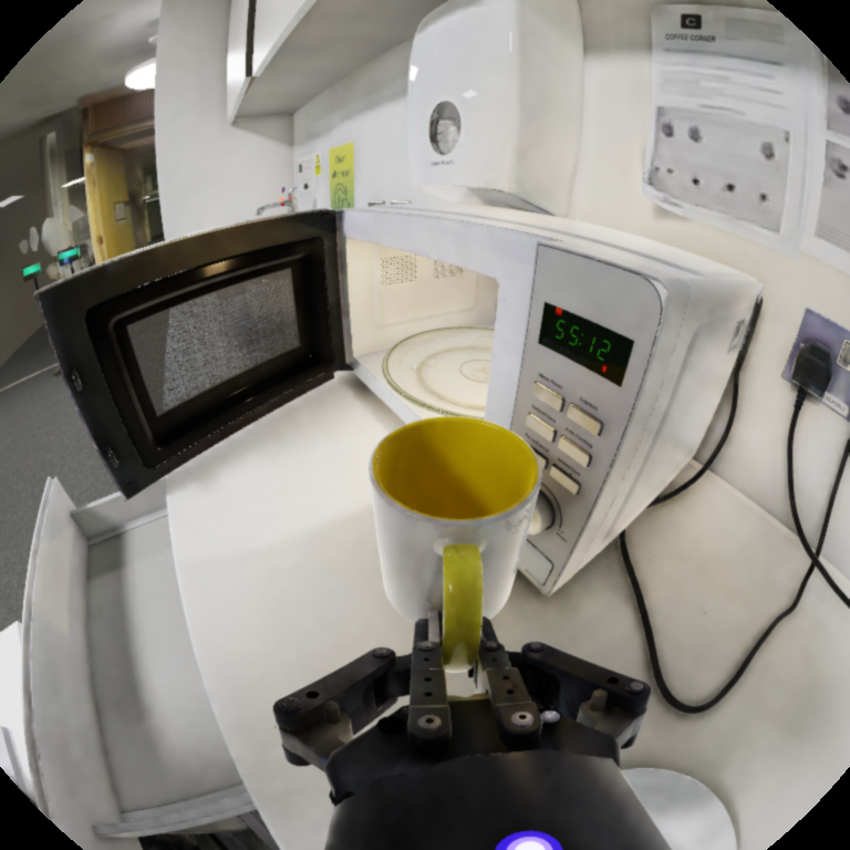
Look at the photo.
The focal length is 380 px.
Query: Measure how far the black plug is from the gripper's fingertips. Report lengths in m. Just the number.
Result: 0.412
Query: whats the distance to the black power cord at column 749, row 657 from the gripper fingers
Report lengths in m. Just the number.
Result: 0.281
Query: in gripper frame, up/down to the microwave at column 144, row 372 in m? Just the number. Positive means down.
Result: -0.168
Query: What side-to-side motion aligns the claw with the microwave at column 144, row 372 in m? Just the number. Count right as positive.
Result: -0.304
